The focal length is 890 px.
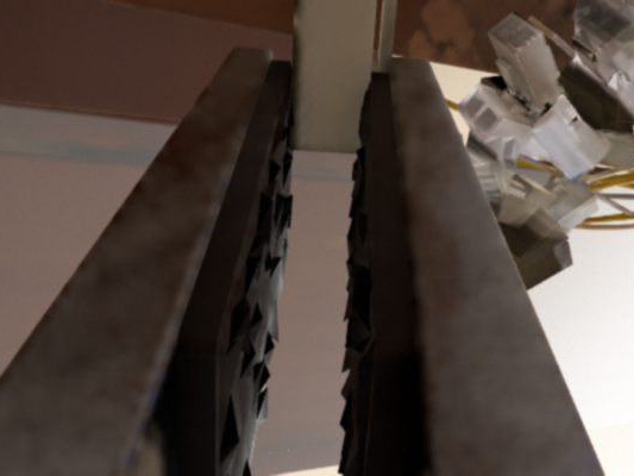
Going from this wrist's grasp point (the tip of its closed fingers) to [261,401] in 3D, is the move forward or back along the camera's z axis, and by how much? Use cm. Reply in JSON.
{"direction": "back", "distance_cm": 2.5}

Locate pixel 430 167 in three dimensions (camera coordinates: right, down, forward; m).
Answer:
(0.008, -0.005, 0.063)

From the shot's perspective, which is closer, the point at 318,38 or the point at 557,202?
the point at 318,38

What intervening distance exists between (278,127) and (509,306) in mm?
34

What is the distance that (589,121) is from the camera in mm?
205

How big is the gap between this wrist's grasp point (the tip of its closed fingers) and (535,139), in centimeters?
11.4

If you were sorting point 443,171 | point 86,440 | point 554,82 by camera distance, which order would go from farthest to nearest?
1. point 554,82
2. point 443,171
3. point 86,440

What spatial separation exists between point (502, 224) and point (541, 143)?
0.033 meters

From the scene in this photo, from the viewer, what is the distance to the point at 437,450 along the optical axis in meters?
0.036

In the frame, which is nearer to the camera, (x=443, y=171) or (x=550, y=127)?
(x=443, y=171)

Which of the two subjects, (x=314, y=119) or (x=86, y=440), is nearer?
(x=86, y=440)

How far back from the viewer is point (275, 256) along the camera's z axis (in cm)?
8.1

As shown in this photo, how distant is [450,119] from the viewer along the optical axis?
73mm

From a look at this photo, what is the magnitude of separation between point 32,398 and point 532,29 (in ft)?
0.537

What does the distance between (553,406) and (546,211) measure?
0.192 meters

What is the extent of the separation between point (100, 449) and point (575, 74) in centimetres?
19.4

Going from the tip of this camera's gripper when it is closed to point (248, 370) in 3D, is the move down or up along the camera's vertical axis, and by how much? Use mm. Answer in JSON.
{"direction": "down", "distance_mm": 16}

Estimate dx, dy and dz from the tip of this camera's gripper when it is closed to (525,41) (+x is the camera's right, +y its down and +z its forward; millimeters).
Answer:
(42, -33, 90)

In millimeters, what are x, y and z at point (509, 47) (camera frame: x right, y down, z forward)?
(40, -40, 183)

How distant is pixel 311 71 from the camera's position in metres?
0.083

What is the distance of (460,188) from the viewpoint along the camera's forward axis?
0.060 meters

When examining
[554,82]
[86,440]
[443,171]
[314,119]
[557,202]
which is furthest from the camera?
[557,202]

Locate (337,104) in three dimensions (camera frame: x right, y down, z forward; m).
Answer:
(0.002, -0.013, 0.085)

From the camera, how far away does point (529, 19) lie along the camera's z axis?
201 mm

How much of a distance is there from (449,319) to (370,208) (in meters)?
0.016

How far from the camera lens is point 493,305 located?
0.047 metres

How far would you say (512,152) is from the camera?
19.1 centimetres
